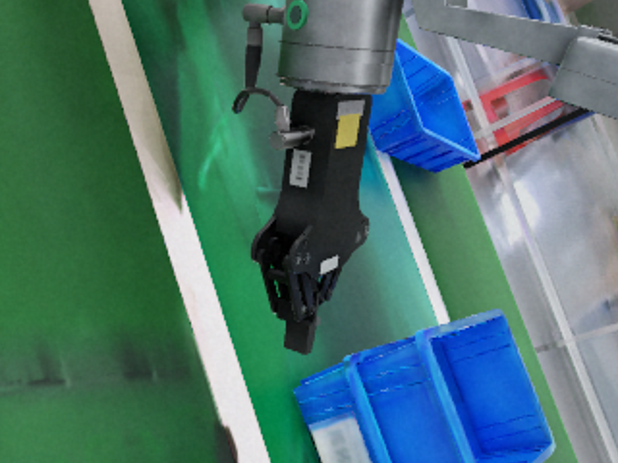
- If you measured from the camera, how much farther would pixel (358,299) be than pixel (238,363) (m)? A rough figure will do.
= 0.21
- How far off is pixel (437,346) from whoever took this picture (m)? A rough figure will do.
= 0.72
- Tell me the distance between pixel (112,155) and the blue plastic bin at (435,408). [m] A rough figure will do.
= 0.30
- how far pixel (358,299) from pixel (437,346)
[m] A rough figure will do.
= 0.09
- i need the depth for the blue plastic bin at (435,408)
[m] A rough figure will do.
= 0.54
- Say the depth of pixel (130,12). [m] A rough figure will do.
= 0.62
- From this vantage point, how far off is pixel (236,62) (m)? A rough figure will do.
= 0.74
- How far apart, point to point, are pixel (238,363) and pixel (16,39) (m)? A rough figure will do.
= 0.28
